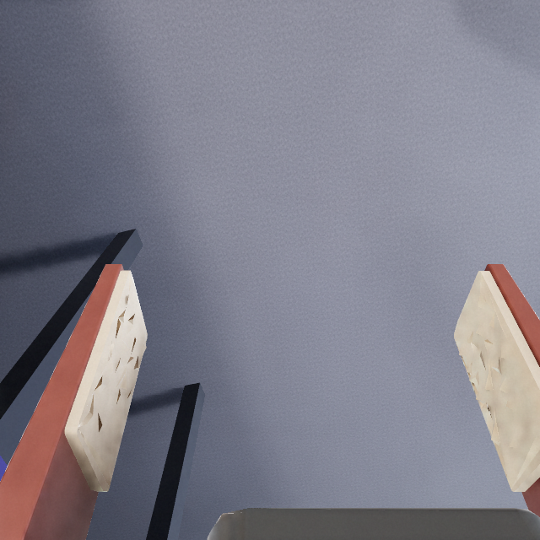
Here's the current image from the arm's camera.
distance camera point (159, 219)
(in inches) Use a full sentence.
The camera's distance to point (159, 219) comes out to 38.7 inches.
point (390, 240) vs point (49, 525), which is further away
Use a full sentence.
Between point (390, 240) and point (49, 525), the greater distance from the camera belongs to point (390, 240).
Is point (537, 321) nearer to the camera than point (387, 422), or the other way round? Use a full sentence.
Of point (387, 422) and point (537, 321), nearest the camera position is point (537, 321).
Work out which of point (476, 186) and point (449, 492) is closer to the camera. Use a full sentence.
Checking point (476, 186) against point (449, 492), the one with less depth is point (476, 186).
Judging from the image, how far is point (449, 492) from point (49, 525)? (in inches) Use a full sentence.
The direct distance between point (449, 492) and point (49, 525) works out to 59.1 inches.
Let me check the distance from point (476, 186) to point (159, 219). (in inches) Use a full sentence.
Going straight from point (476, 186) to point (159, 219) covers 25.4 inches.
